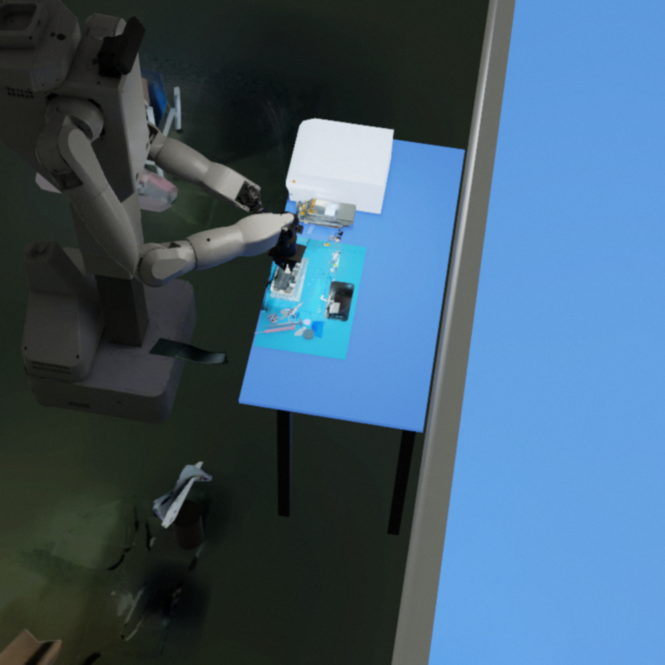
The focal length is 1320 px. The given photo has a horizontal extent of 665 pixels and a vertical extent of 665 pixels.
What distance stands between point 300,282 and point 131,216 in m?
0.564

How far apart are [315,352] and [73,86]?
3.520ft

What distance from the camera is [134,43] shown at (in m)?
3.461

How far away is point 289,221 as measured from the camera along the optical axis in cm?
388.0

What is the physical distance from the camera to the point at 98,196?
11.641ft

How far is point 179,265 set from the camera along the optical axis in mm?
3720

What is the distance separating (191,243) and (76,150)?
0.449 meters

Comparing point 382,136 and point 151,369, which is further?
point 151,369

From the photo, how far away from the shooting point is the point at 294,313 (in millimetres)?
4058

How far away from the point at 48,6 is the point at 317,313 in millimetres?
1205

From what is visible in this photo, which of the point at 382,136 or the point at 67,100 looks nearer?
the point at 67,100

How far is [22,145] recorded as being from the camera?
373.6 centimetres

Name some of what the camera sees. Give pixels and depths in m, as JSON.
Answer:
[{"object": "black phone screen", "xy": [338, 295], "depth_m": 4.095}, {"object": "white machine", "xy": [349, 154], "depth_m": 4.218}, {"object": "blue repair mat", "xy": [349, 255], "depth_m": 4.185}]

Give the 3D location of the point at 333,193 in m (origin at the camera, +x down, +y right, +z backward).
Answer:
(-0.446, 0.004, -4.223)

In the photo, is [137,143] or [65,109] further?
[137,143]

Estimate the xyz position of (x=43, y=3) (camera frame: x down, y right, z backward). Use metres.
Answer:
(-0.866, -0.761, -3.473)

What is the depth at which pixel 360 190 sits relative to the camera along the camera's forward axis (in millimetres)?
4190

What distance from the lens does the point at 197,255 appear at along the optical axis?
3.753m
